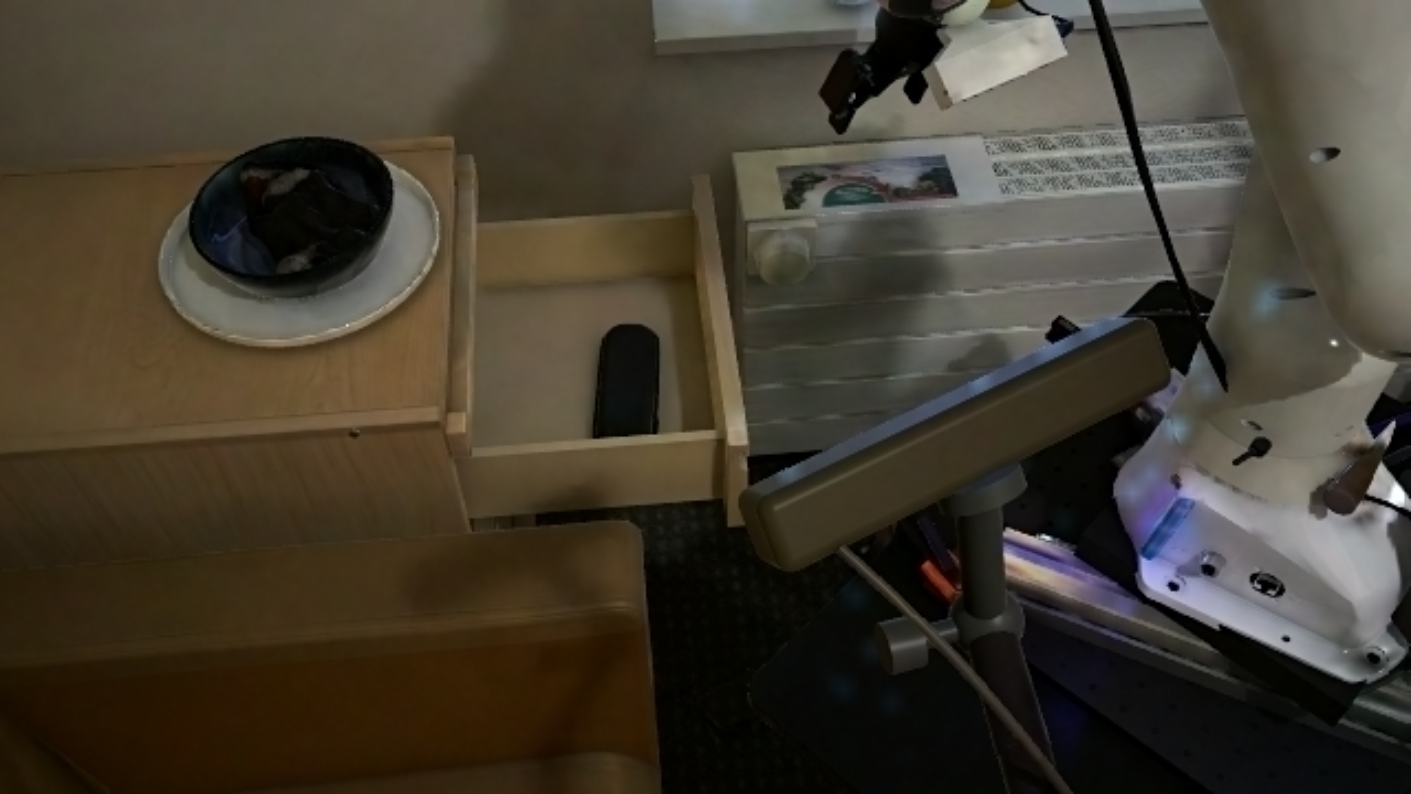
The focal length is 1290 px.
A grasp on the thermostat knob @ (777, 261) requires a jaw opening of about 6 cm.
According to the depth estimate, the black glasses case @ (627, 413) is 131 cm from the camera.
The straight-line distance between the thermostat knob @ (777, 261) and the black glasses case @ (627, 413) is 28 cm.
